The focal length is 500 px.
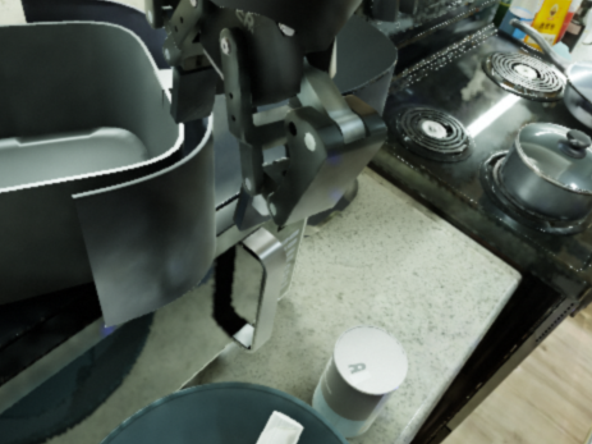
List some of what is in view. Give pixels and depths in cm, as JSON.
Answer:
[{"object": "dark pot", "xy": [545, 196], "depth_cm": 86.1}, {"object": "canister", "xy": [356, 356], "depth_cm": 58.0}]

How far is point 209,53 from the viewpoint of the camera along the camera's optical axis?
205 mm

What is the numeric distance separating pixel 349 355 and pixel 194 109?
39.3 centimetres

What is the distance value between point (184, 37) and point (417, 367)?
640 millimetres

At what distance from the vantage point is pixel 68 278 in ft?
1.32

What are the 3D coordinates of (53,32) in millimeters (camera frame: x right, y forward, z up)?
(-213, 457, 167)

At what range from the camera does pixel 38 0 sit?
18.26 inches

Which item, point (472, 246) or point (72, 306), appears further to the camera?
point (472, 246)

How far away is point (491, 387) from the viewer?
3.593ft

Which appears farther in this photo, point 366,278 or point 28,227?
point 366,278

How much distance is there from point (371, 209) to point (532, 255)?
0.966 ft

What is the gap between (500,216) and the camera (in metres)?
0.90

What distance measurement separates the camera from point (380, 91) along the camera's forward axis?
2.422ft

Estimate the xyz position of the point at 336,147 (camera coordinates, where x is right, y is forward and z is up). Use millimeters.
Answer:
(13, 155, 23)

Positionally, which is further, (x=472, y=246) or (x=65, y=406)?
(x=472, y=246)

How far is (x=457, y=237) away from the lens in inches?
36.24

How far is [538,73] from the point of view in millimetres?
1280

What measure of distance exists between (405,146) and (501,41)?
26.16 inches
